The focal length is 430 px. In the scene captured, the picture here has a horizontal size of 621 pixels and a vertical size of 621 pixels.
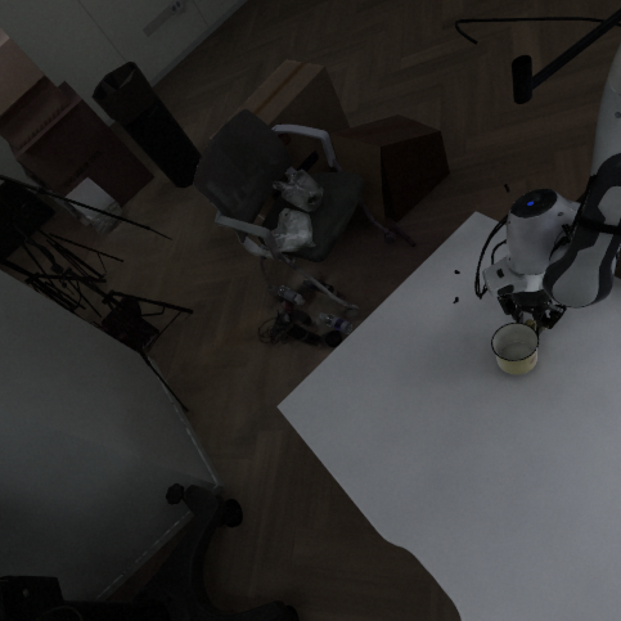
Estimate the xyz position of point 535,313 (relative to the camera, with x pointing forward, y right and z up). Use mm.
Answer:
(878, 480, -17)

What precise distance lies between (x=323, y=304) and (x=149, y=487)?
120.3 centimetres

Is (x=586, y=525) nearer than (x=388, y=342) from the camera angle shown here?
Yes

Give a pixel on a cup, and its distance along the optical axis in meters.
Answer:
[516,346], 0.978 meters

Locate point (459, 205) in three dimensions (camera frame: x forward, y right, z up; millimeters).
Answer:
(2283, 800, 505)

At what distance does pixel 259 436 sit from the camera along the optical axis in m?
2.05

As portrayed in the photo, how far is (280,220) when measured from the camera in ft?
6.92

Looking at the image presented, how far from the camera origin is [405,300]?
1210 millimetres

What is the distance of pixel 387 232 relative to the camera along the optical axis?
2.29m

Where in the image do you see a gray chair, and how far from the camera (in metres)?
(235, 148), 2.065 metres

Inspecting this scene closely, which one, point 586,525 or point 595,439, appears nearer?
point 586,525

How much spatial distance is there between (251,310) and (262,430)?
2.482 ft

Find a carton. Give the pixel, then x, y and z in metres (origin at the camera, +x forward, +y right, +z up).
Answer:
(409,171), at (2.246, 0.524, 0.651)

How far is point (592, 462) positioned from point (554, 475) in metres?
0.07

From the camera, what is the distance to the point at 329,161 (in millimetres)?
2144

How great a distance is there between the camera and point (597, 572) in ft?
2.24

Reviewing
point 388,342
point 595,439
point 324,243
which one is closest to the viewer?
point 595,439

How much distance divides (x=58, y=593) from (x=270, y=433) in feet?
3.39

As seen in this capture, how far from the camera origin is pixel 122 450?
1.56 m

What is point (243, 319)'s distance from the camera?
2.54m
